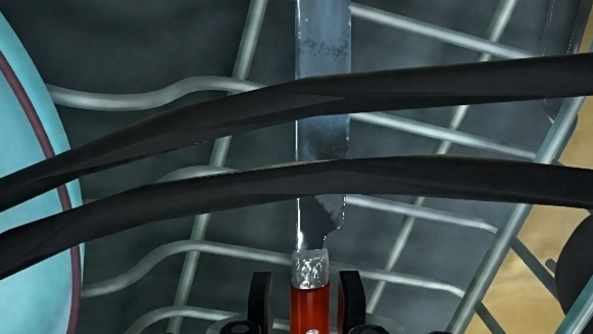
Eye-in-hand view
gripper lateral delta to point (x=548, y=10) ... 8.5 centimetres to the right
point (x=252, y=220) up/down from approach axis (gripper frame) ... 1.8 centimetres up
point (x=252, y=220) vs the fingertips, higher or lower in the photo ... higher
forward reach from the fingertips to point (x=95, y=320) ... 2.9 centimetres
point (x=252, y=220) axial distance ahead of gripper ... 3.0 centimetres
